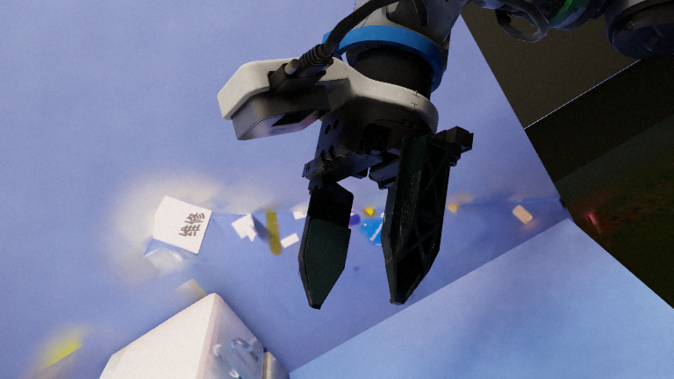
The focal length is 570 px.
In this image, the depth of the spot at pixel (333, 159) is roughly 31.6 centimeters.
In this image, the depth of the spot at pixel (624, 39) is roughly 34.3 centimeters.
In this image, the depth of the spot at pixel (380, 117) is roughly 29.9 centimeters.
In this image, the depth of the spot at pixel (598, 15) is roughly 36.0 centimeters.
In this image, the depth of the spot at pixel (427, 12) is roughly 32.7 centimeters.
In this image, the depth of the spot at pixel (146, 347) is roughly 53.4 centimeters.
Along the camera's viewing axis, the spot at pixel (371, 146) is 29.8 centimeters out.
